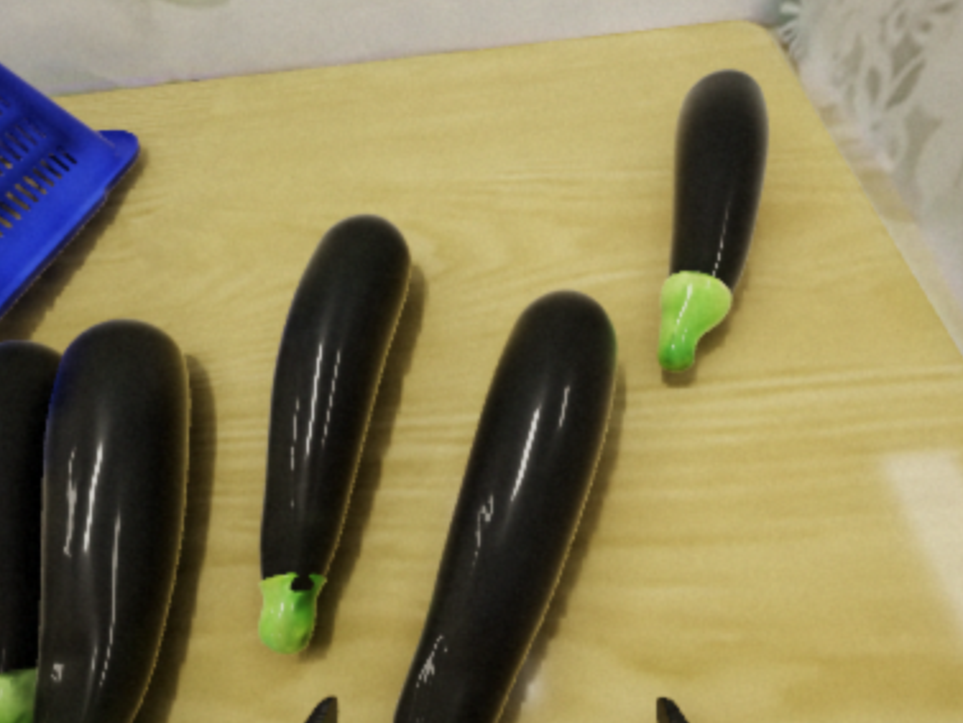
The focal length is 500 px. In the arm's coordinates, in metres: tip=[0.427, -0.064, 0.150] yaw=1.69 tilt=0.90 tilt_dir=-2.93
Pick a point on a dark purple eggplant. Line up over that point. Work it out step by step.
Dark purple eggplant: at (501, 553)
Going straight down, the gripper lands at: (528, 689)
Error right in the picture: about -0.003 m
Error up in the picture: about 0.031 m
Picture right, in the arm's axes = (cos(yaw), sin(yaw)) = (cos(1.69), sin(1.69)) = (-0.119, 0.993)
Picture up, in the arm's axes = (-sin(yaw), cos(yaw)) = (-0.993, -0.119)
Move = error right * picture right + error up * picture up = -0.003 * (-0.119, 0.993) + 0.031 * (-0.993, -0.119) = (-0.030, -0.007) m
New position = tip + move = (0.427, -0.064) + (-0.030, -0.007) = (0.397, -0.071) m
Length of the move = sqrt((-0.030)^2 + (-0.007)^2) = 0.031 m
Lined up before moving (within 0.02 m)? 0.031 >= 0.02, so no
